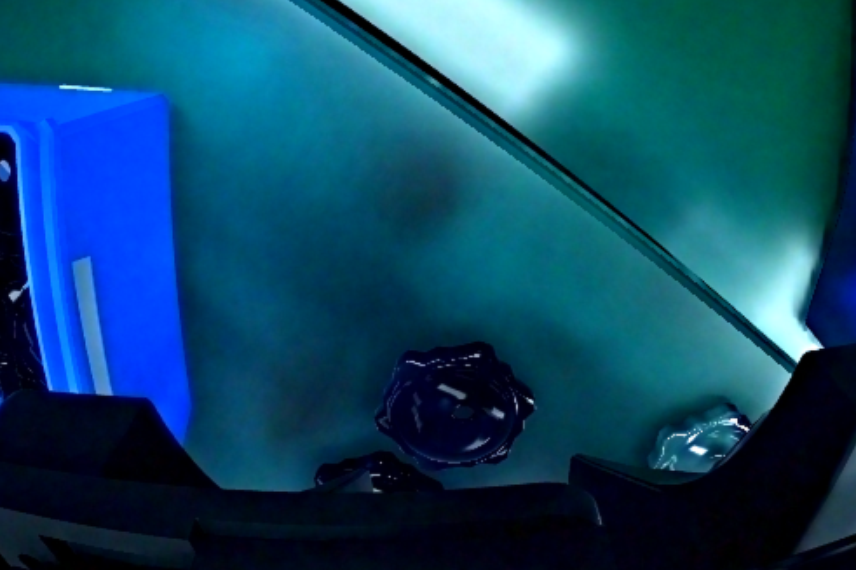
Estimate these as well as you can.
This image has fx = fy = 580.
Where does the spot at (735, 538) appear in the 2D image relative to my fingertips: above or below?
below

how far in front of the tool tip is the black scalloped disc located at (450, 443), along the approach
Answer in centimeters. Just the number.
1.5

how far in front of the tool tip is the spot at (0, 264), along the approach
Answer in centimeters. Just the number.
2.8

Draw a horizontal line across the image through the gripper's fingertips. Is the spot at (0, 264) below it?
no

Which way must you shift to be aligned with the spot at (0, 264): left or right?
left

